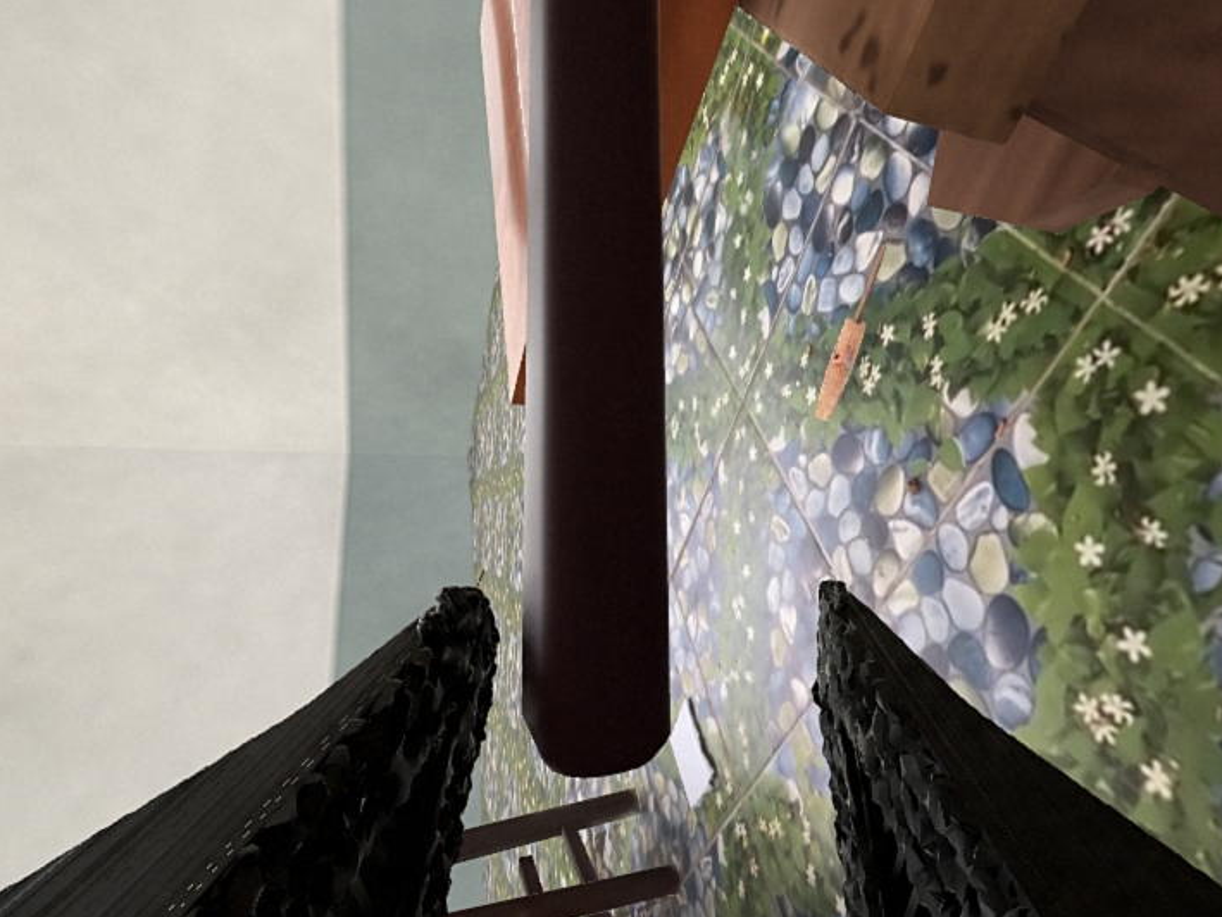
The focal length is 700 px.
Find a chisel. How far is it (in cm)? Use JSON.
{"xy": [831, 395], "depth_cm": 77.3}
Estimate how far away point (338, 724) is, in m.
0.069
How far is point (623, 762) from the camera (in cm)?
8.4
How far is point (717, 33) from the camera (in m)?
0.113
